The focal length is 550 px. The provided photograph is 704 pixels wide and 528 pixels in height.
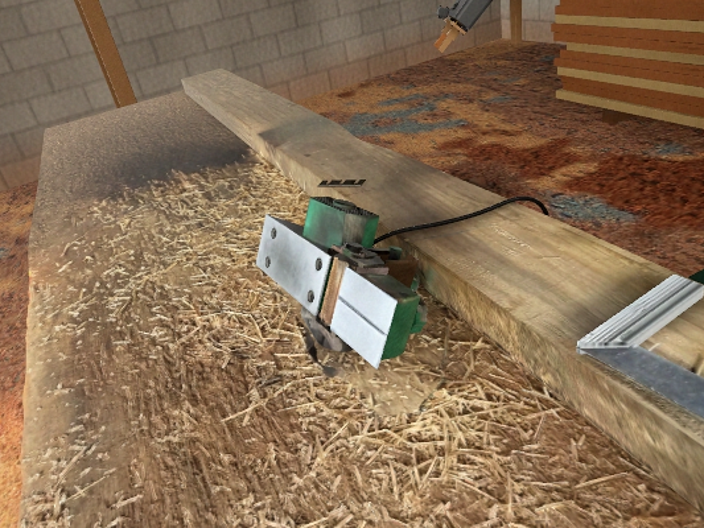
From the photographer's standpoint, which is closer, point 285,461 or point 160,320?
point 285,461

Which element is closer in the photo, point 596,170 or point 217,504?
point 217,504

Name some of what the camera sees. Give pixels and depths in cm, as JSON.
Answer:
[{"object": "electric hand planer", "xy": [321, 255], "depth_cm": 65.9}]

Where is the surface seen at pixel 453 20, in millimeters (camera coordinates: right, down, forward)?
(229, -550, 1244)

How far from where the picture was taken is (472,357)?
0.636m

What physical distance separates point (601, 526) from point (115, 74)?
2.752 metres

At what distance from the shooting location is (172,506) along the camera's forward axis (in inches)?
21.01

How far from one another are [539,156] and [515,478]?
9.416 feet

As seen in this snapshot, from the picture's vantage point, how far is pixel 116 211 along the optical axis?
4.106ft

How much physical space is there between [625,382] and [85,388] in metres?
0.637

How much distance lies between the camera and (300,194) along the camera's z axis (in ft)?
3.714

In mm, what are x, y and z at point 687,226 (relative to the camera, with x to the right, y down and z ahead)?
(1361, -153, 2257)

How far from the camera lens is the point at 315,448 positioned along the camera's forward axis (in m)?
0.564

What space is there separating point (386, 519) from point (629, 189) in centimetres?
253.6

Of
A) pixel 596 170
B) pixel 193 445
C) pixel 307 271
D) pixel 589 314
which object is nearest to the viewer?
pixel 589 314

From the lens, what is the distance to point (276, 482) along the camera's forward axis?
1.753ft

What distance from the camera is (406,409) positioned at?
0.587 meters

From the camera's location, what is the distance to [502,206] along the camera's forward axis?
794 mm
